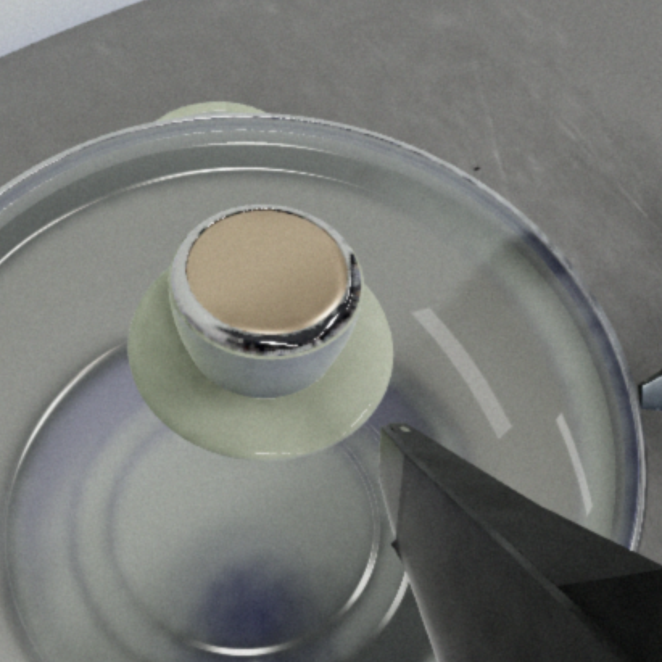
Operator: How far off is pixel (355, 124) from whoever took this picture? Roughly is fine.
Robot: It's about 52 cm away.
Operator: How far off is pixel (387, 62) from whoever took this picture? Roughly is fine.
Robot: It's about 56 cm away.
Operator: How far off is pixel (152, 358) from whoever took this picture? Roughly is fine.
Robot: It's about 20 cm away.
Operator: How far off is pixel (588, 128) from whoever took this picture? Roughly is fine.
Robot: It's about 55 cm away.
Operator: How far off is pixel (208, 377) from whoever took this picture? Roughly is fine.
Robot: It's about 19 cm away.
